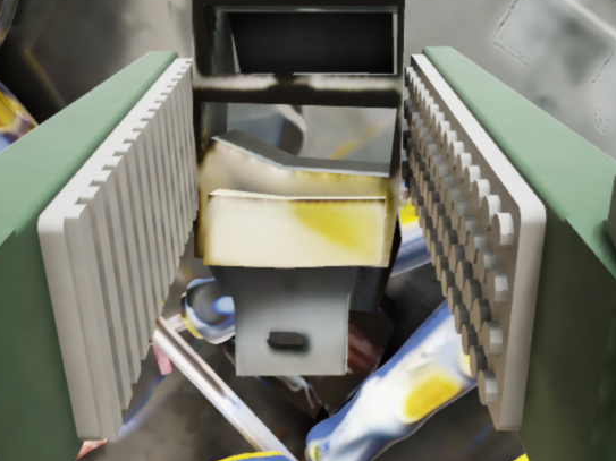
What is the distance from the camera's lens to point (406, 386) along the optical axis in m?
0.203

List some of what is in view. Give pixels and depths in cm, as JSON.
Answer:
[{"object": "screwdriver", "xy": [413, 377], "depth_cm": 20.2}, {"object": "black switch module", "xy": [325, 242], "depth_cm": 11.0}]

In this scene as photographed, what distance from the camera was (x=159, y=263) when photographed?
0.087 metres

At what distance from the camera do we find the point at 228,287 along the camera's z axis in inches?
5.10

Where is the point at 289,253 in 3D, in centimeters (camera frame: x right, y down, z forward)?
(-0.3, 0.3, 11.1)

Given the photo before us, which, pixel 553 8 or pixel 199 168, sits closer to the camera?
pixel 199 168

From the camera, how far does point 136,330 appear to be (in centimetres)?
7.6

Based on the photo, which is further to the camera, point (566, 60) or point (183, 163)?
point (566, 60)

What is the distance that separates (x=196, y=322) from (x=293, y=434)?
55 millimetres

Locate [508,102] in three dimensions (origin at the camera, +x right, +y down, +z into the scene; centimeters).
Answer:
(2.3, -1.5, 8.3)

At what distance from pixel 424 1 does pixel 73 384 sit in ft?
0.556

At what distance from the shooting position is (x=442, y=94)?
9.1cm

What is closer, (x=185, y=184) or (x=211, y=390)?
(x=185, y=184)

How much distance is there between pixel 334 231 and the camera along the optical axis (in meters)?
0.111

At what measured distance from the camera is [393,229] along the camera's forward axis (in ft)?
0.367

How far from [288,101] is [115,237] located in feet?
0.164

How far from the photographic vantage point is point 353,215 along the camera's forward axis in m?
0.110

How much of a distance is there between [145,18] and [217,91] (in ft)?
0.385
